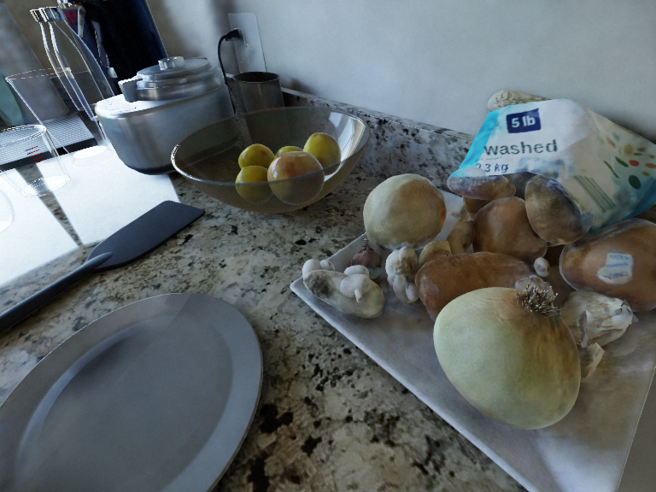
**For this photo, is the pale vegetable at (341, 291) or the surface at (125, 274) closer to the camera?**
the pale vegetable at (341, 291)

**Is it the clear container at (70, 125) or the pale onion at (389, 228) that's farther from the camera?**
the clear container

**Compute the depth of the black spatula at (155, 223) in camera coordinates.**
approximately 476 millimetres

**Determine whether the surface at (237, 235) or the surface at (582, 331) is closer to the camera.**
the surface at (582, 331)

